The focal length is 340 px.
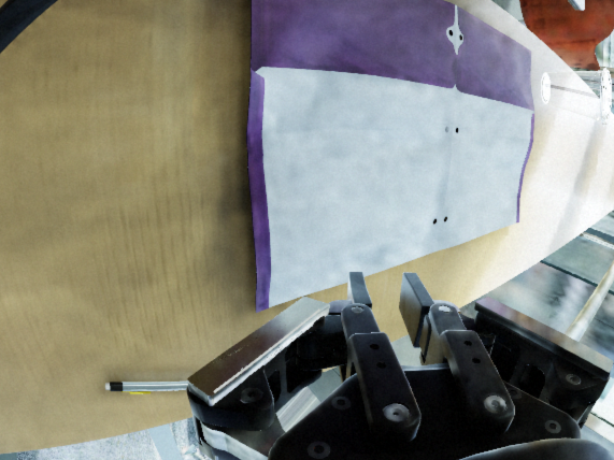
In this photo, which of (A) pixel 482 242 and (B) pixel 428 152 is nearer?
(B) pixel 428 152

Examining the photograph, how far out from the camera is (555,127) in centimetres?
52.1

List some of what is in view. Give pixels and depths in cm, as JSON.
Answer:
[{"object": "pen", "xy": [130, 388], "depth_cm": 22.9}]

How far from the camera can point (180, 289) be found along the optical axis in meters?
0.239

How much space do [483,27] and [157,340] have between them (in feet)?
1.585

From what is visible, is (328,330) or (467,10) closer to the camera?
(328,330)

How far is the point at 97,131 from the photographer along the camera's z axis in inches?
6.92

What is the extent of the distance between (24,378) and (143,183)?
0.627ft

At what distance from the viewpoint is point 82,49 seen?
6.03 inches

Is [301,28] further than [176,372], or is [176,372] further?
[176,372]

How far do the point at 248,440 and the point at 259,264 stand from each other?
0.180 m

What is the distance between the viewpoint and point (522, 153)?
0.443 meters

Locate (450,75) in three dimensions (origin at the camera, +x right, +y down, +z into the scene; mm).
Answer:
(150, -164, 307)

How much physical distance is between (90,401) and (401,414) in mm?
277

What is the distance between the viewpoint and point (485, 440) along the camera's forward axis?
6.1 cm

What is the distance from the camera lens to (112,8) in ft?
0.502

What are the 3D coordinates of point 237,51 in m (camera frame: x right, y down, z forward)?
(-0.048, -0.123, 0.206)

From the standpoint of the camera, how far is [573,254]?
3.472ft
